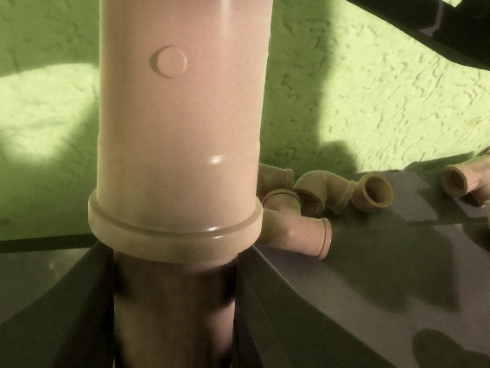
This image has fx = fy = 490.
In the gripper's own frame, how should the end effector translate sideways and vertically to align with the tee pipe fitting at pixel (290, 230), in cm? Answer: right by 9.3 centimeters / down by 17.7 centimeters
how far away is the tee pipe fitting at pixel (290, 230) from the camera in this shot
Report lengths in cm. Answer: 39.9 centimeters
